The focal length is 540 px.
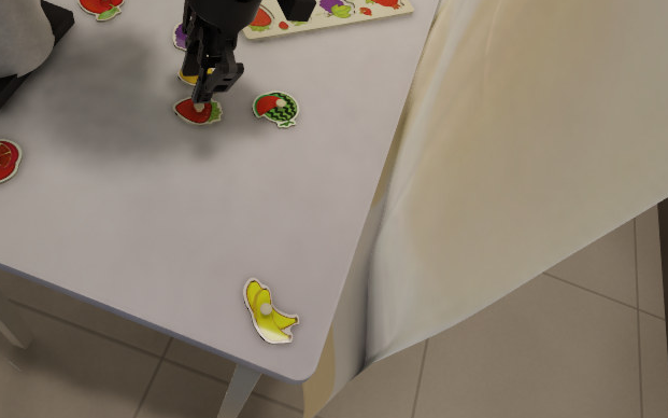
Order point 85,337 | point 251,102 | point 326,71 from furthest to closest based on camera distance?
1. point 85,337
2. point 326,71
3. point 251,102

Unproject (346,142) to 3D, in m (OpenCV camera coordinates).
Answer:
(0.017, -0.089, 0.723)

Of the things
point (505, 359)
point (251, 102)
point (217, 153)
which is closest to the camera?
point (217, 153)

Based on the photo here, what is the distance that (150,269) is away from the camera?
0.574m

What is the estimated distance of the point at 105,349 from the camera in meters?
1.216

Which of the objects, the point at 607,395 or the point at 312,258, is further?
the point at 607,395

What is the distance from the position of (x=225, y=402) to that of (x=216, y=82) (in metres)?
0.620

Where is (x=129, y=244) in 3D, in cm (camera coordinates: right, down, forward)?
(-22.2, 3.8, 58.2)

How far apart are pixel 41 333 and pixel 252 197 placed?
2.746ft

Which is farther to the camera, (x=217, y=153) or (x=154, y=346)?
(x=154, y=346)

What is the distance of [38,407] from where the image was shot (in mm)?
1129

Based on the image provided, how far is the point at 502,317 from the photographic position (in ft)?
4.952

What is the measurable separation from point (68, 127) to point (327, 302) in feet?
1.212

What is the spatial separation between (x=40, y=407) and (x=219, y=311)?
0.810 metres

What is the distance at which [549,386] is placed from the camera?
1444 millimetres

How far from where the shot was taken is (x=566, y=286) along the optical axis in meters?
1.612

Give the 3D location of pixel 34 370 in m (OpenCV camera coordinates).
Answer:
(-0.649, 0.348, 1.160)

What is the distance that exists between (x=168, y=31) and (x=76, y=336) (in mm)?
795

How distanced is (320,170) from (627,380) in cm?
125.8

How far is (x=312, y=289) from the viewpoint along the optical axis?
609 millimetres

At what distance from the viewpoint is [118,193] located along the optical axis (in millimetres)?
607

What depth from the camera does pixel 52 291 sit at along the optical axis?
1247 mm

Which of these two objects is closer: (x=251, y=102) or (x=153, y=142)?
(x=153, y=142)
